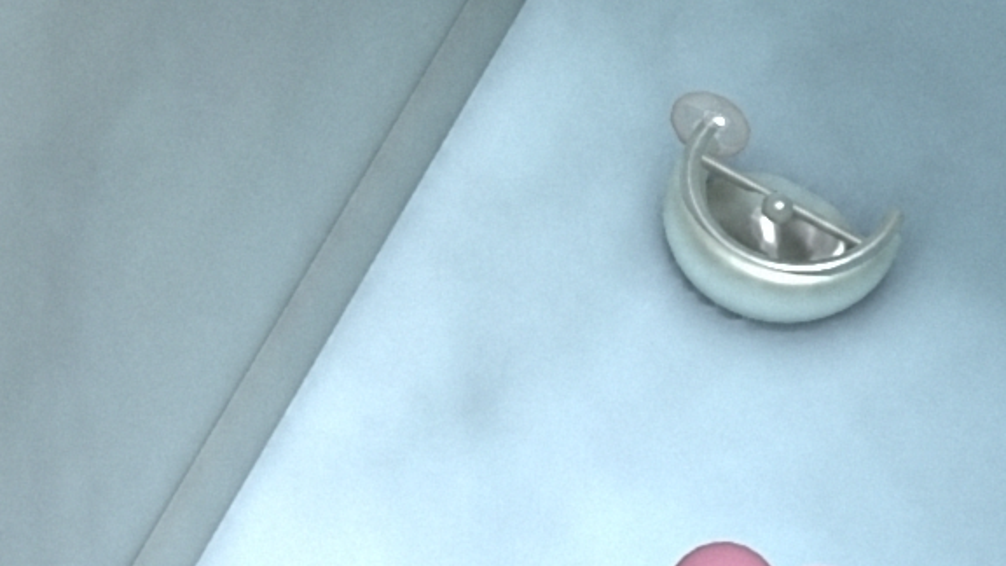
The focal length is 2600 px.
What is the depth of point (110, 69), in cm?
23.4
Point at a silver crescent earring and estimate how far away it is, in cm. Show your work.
Location: (757, 261)
Endpoints: (672, 168), (866, 294)
Size in the image = sqrt((866 - 672)^2 + (294 - 168)^2) = 231 px
Real size: about 2.6 cm
Depth = focal length * real size / size in the image = 2600 * 2.6 / 231 = 29.3 cm
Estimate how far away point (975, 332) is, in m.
0.29
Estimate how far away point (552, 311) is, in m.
0.30
